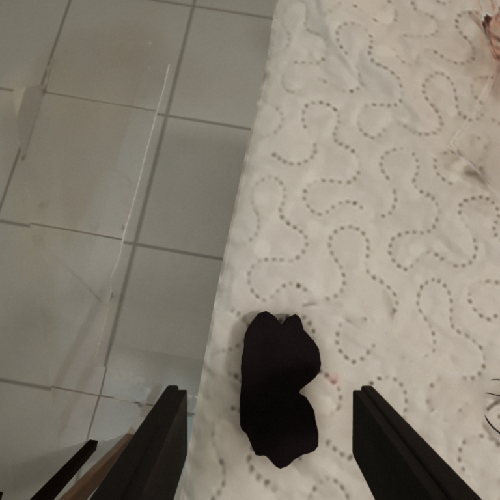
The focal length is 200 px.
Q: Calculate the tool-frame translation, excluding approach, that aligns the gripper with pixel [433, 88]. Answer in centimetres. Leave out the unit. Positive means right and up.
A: (9.1, 14.4)
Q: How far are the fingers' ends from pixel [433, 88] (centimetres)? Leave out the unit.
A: 17.5
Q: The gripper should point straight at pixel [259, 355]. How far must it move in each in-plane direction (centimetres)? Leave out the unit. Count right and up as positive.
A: (-0.3, 1.2)
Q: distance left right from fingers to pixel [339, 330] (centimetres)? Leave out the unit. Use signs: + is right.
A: 3.5
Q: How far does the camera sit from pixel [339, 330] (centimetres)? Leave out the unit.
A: 9.5
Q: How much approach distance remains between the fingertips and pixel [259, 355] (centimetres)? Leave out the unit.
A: 1.9
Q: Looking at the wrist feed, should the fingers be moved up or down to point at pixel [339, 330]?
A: up
